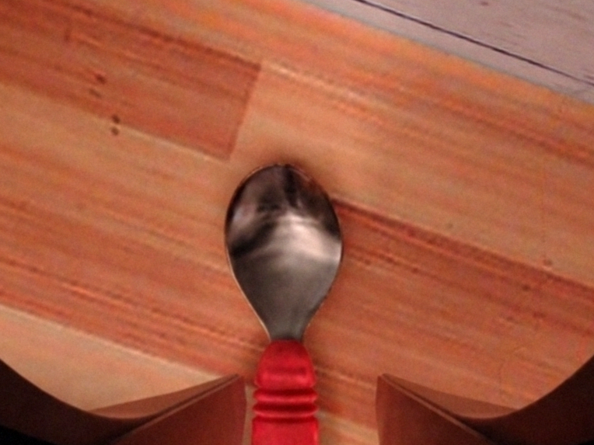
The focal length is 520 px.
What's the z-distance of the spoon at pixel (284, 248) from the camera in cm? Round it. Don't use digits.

Fifteen centimetres.

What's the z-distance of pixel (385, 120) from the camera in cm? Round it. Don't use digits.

Fifteen centimetres.

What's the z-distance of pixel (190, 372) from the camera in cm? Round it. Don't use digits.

Fifteen centimetres.

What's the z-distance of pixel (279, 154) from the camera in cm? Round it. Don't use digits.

Fifteen centimetres.

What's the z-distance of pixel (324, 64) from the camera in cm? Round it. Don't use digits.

Fifteen centimetres.

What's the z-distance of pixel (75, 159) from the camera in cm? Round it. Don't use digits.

Fifteen centimetres.

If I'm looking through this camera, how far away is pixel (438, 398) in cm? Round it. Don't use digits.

Eight centimetres.

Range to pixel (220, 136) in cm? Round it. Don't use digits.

Fifteen centimetres.

